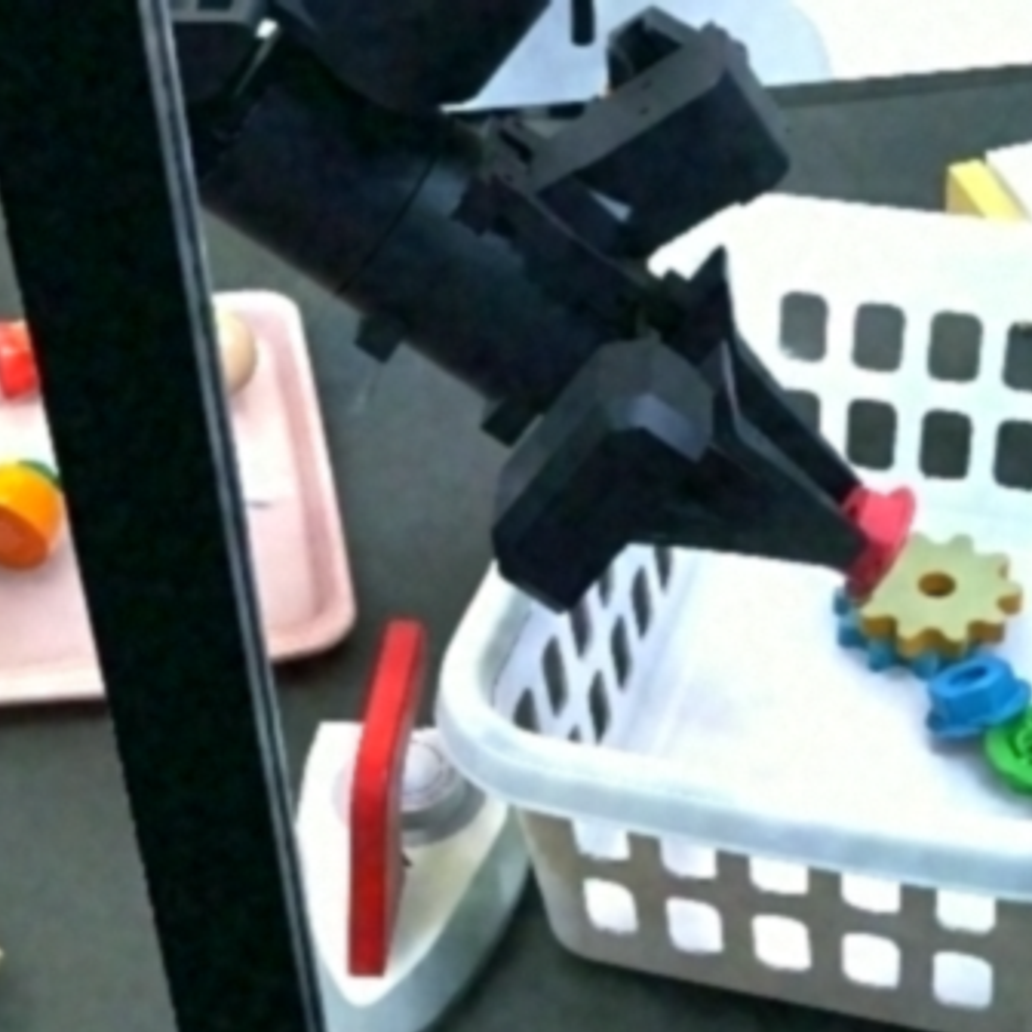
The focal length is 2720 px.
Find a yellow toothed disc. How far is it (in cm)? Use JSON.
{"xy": [984, 588], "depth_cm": 87.4}
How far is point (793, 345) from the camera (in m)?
1.022
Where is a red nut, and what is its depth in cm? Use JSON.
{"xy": [886, 545], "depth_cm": 73.5}
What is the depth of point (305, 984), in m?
0.405
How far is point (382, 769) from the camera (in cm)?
77.8
